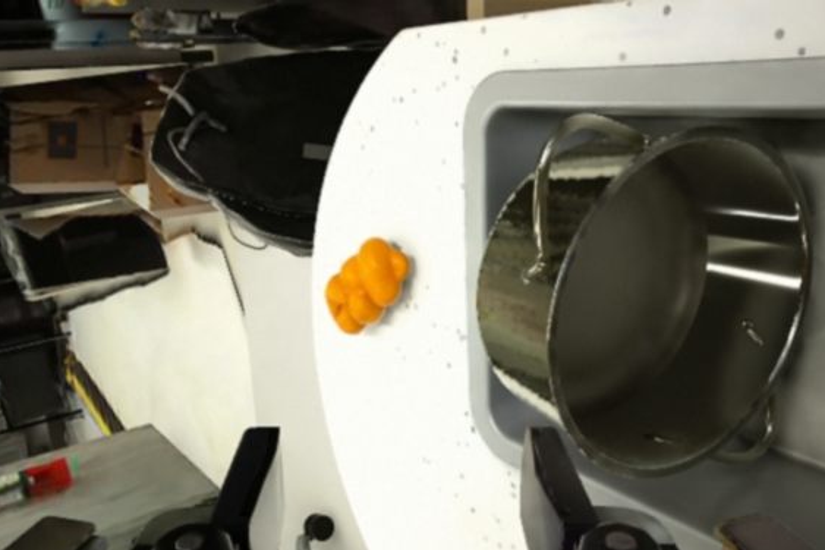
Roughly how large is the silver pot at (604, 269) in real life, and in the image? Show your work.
True size ~ 12.2 cm
Edge pixels: (627, 476), (657, 137)
Size in pixels = sqrt((657 - 627)**2 + (476 - 137)**2) = 340 px
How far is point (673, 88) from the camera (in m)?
0.26
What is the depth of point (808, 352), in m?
0.31
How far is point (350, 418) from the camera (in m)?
0.51
